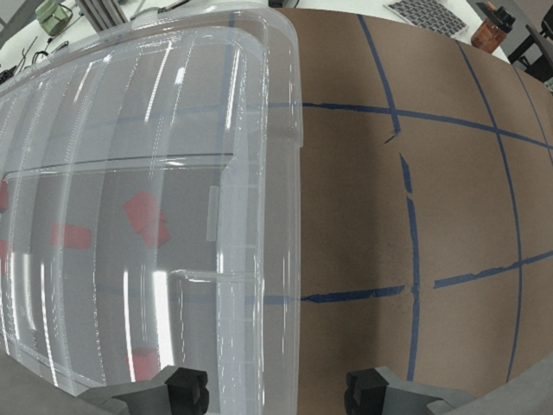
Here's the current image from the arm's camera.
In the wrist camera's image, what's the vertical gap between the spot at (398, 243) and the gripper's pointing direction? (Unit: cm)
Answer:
Up by 6.3cm.
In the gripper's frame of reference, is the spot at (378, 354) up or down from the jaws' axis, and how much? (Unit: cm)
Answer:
Down by 7.4cm.
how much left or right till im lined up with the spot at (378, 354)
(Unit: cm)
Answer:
Right by 12.3cm.
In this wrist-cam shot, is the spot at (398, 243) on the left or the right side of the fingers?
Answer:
Right.
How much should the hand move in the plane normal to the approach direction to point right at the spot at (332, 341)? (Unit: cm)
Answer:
Right by 6.3cm, down by 4.8cm.
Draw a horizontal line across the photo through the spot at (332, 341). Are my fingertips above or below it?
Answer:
Below.
